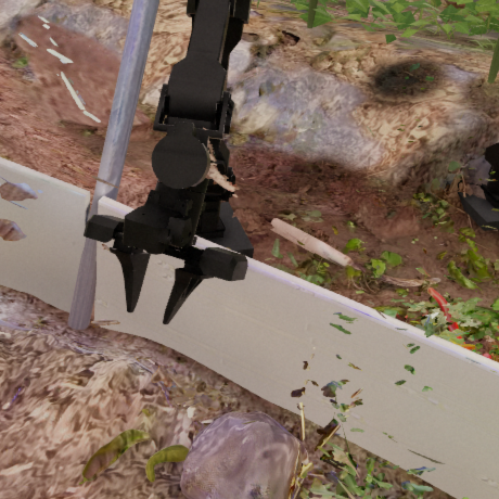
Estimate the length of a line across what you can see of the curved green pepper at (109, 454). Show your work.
Real size ≈ 8.7 cm
Edges: (82, 474), (142, 430)
Apparent size = sqrt((142 - 82)^2 + (474 - 430)^2) = 74 px
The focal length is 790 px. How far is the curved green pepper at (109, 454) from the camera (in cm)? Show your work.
Distance from the camera = focal length * real size / apparent size = 790 * 8.7 / 74 = 92.9 cm
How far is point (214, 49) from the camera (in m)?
0.91
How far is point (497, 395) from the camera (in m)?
0.85
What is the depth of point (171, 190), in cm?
86.9
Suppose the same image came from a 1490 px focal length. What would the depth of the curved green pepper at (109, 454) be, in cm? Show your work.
Distance from the camera = focal length * real size / apparent size = 1490 * 8.7 / 74 = 175.2 cm
